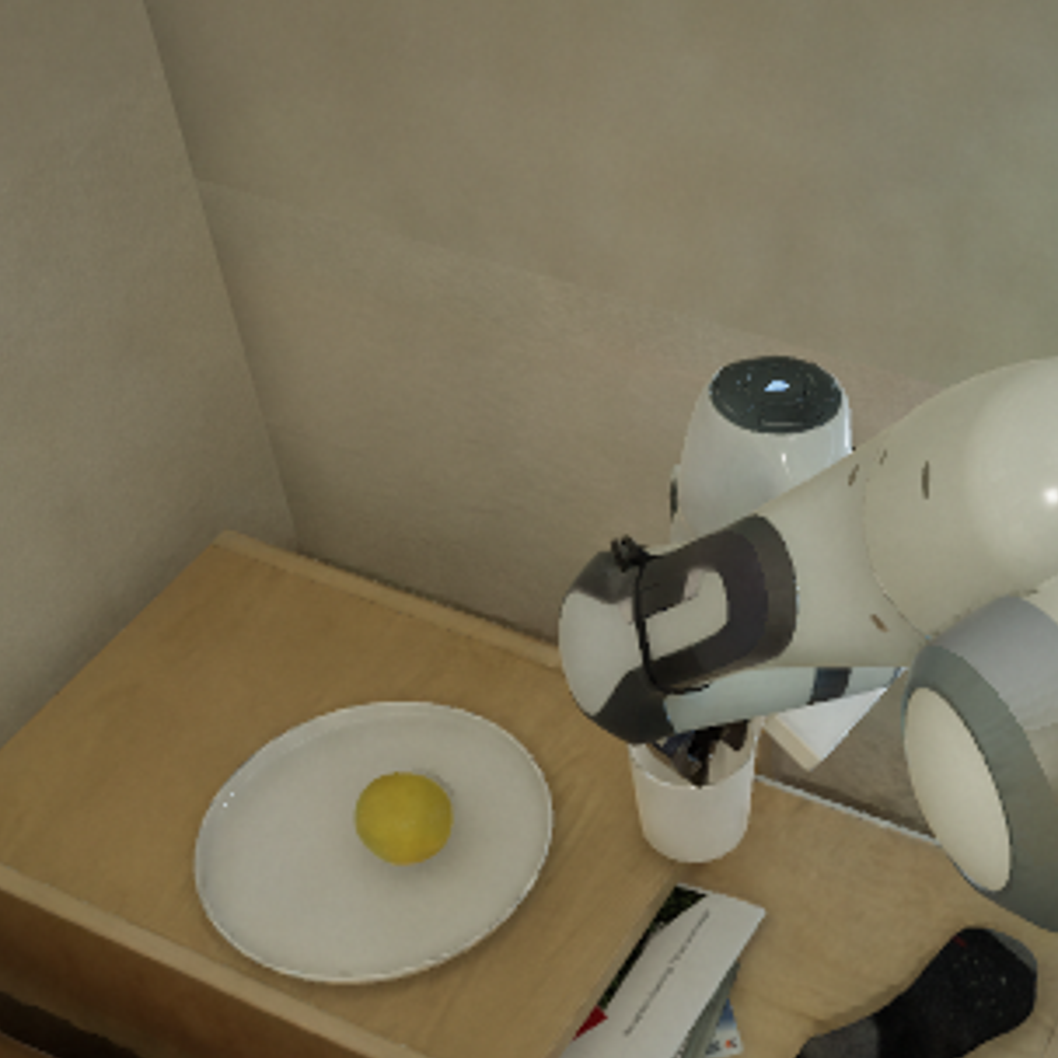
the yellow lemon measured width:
0.07 m.
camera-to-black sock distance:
1.34 m.
